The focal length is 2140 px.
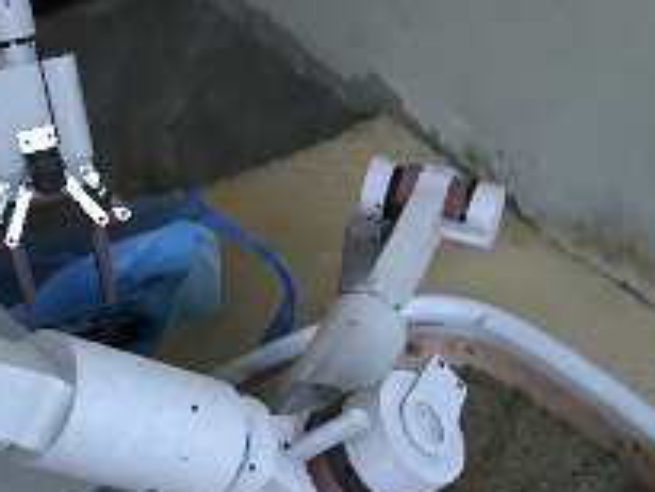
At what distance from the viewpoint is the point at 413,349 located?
1.860 metres

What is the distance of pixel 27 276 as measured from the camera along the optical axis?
1.663m

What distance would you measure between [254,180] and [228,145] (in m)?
0.108

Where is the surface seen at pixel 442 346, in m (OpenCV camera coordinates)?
(0.099, 0.087, 1.855)

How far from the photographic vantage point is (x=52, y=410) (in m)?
1.008

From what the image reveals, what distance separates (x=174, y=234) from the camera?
6.939ft

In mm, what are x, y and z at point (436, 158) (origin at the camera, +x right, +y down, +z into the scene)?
(115, -93, 2260)

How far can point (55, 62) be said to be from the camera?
1.640 m

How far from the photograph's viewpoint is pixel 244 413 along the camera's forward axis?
42.69 inches

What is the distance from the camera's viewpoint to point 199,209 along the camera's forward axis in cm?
187.3

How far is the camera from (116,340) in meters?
1.999

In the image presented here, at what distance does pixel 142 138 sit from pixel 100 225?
2.324 feet

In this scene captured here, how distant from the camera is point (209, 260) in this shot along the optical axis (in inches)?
77.45

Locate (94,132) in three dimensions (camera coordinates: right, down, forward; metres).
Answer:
(-0.261, -0.127, 2.389)
